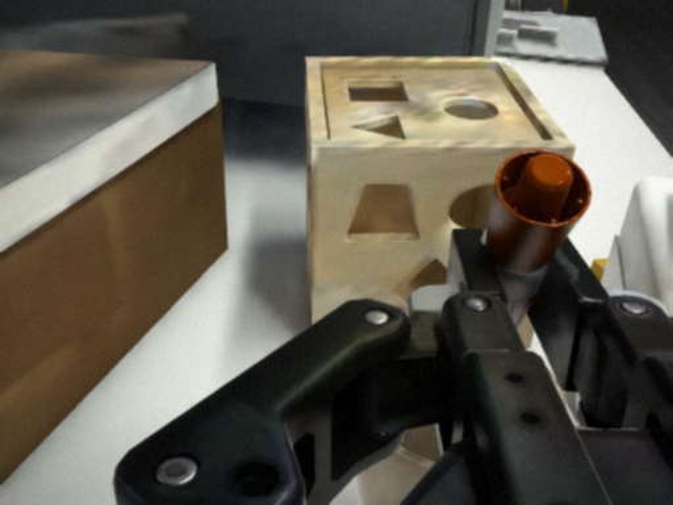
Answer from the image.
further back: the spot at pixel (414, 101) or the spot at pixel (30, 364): The spot at pixel (414, 101).
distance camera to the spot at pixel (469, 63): 18.6 inches.
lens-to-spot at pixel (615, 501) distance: 3.3 inches.
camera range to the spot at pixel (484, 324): 4.7 inches.
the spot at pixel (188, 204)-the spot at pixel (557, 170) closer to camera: The spot at pixel (557, 170).
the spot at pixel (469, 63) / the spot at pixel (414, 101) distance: 3.0 inches.
